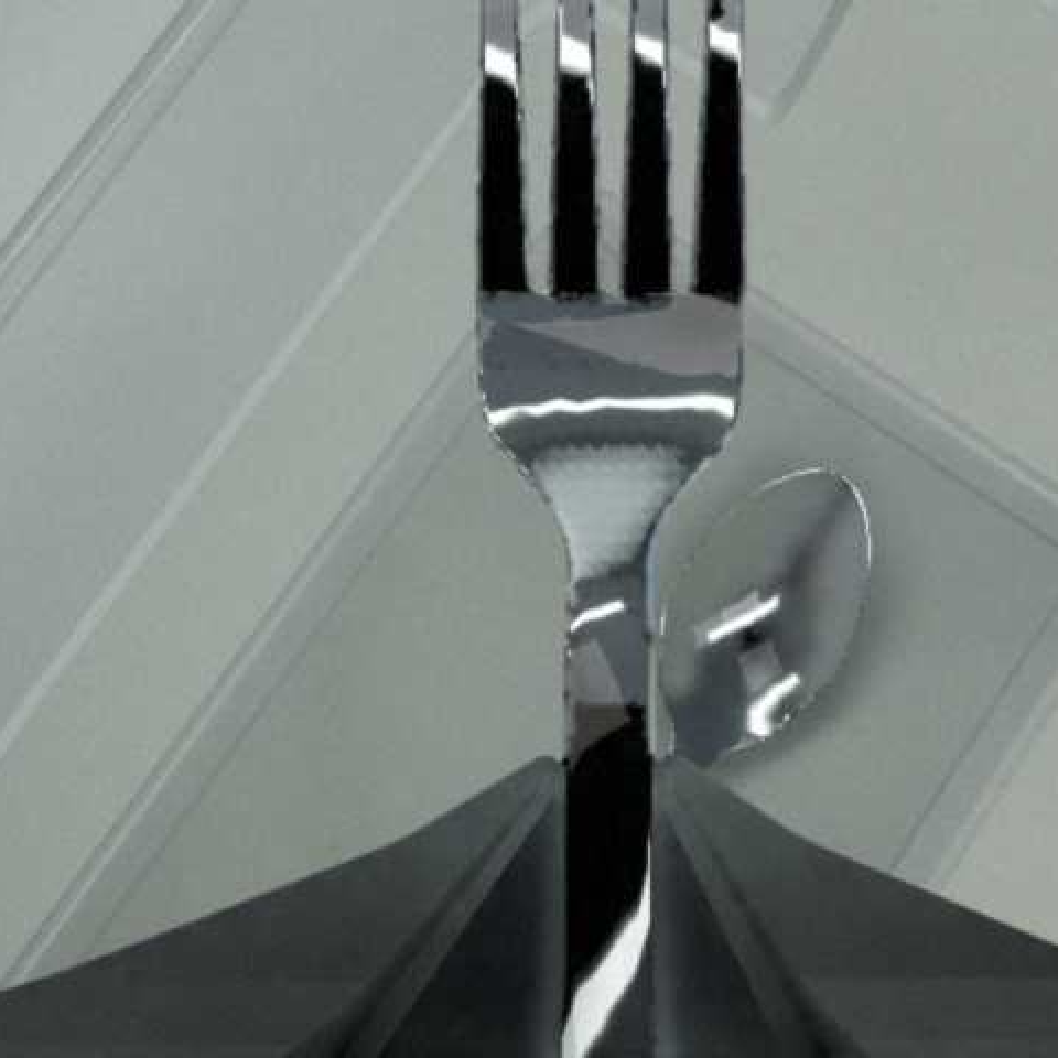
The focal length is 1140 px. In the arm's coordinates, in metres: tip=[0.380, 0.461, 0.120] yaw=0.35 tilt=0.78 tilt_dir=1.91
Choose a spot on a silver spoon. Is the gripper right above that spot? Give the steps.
Silver spoon: pixel (759, 609)
Where the gripper would land: (608, 721)
Gap right in the image ≈ 0.033 m
Gap up in the image ≈ 0.024 m
Image right, in the arm's axes = (cos(yaw), sin(yaw)) = (cos(0.35), sin(0.35)) = (0.939, 0.343)
Image up, in the arm's axes = (-sin(yaw), cos(yaw)) = (-0.343, 0.939)
Move = gap right · image right + gap up · image up = 0.033 · (0.939, 0.343) + 0.024 · (-0.343, 0.939) = (0.023, 0.034) m
Target = tip + move = (0.380, 0.461) + (0.023, 0.034) = (0.403, 0.495) m
Length of the move = √(0.023² + 0.034²) = 0.041 m
Lined up (within 0.02 m)? 0.041 ≥ 0.02, so no
